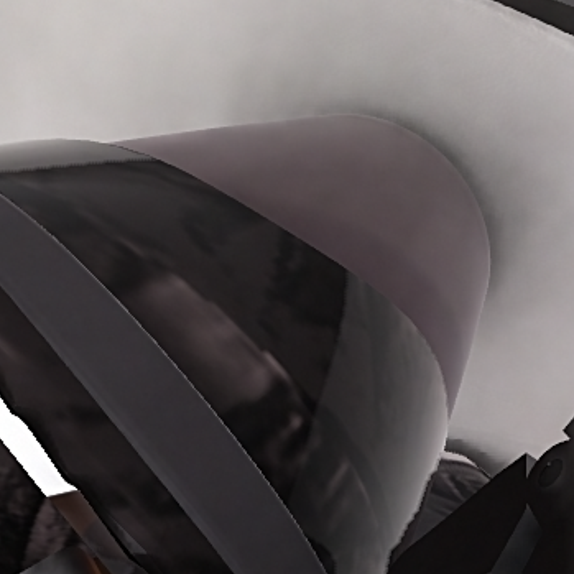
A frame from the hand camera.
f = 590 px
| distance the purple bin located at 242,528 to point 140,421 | 2.1 cm |
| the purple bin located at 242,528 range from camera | 8.2 cm |
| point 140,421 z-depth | 8.0 cm |
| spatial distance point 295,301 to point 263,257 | 1.2 cm |
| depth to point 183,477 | 7.9 cm |
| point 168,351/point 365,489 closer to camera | Point 168,351 |
